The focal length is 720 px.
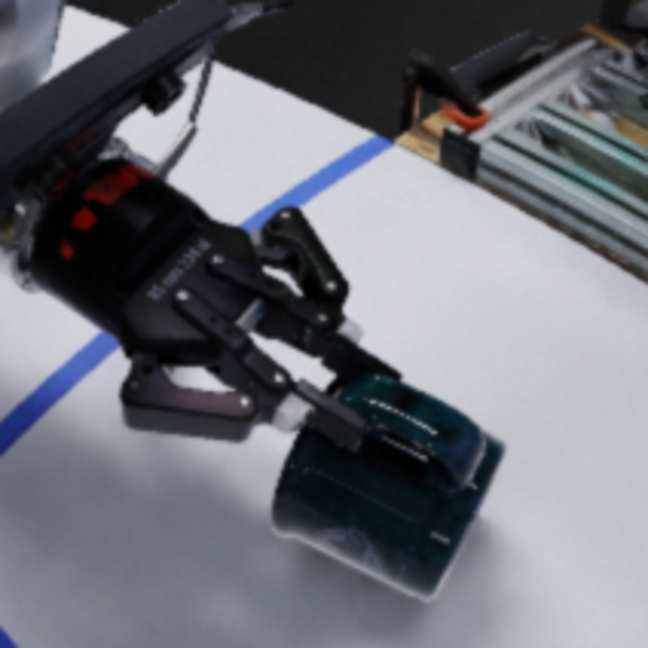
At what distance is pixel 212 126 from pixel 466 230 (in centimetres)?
27.4

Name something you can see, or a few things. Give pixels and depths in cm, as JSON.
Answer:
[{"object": "dark teal mug", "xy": [414, 490], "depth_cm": 32.6}]

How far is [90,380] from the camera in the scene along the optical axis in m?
0.496

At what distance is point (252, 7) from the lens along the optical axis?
0.337 meters

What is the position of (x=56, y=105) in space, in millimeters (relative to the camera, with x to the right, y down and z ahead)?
(-104, -86, 259)

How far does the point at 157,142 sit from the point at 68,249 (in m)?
0.390

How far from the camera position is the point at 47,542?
418 millimetres

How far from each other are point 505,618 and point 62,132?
0.331 m

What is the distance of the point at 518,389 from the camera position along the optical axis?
0.474 metres

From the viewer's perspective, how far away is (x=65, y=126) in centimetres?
26.1

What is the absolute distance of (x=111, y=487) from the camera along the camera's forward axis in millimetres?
440

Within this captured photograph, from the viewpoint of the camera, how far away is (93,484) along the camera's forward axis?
443mm

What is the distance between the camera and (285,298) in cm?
33.1

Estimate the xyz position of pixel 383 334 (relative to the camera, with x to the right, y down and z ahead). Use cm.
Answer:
(4.2, 0.8, 50.8)

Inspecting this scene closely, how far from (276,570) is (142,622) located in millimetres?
85
